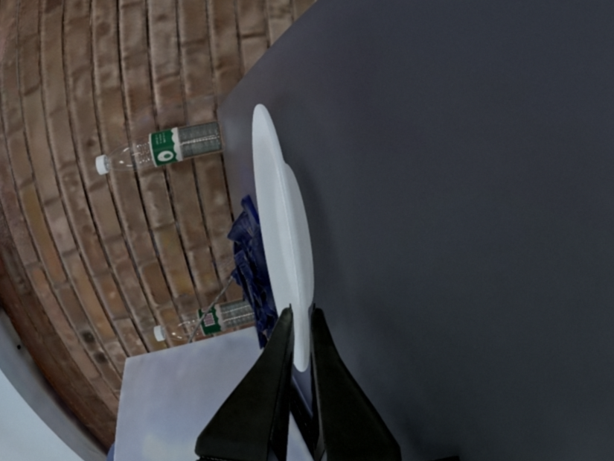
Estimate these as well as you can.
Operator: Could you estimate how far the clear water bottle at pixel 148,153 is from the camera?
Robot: 43.8 cm
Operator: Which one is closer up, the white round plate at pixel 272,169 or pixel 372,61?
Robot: Pixel 372,61
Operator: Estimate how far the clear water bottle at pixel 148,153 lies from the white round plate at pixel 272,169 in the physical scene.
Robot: 36.4 cm
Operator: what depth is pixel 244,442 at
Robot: 5.8 cm
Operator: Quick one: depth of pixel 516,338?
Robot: 4.8 cm
